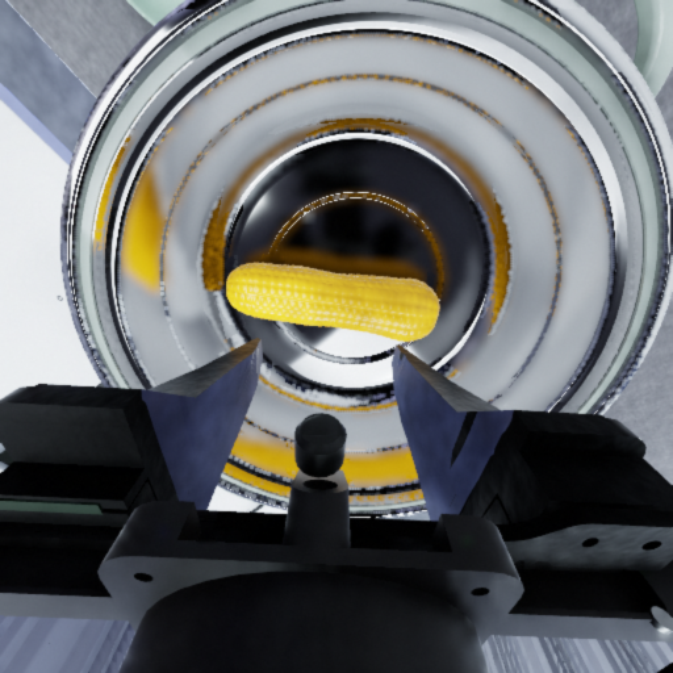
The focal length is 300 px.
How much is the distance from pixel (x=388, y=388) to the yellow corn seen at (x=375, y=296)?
approximately 9.7 cm
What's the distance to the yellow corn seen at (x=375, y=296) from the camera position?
approximately 17.1 cm
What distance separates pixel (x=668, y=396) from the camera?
approximately 30.8 cm
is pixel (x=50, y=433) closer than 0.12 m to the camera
yes
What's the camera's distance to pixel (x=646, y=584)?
approximately 6.0 cm
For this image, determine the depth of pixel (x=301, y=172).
approximately 16.8 cm
